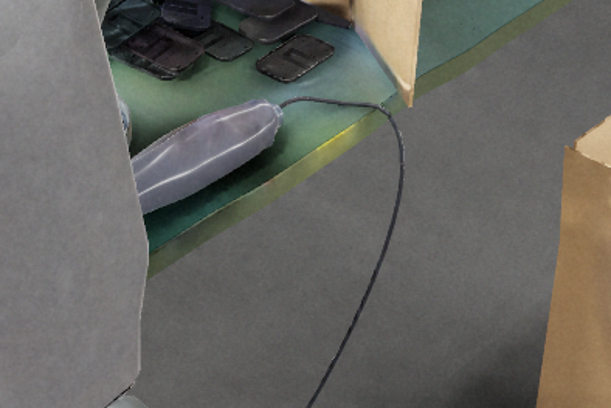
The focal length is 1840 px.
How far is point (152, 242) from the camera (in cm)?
131.0
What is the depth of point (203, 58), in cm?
151.6
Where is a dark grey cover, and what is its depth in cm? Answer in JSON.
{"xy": [261, 2], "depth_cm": 157.4}
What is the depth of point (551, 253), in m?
2.507
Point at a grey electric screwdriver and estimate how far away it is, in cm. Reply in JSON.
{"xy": [238, 143], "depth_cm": 136.9}
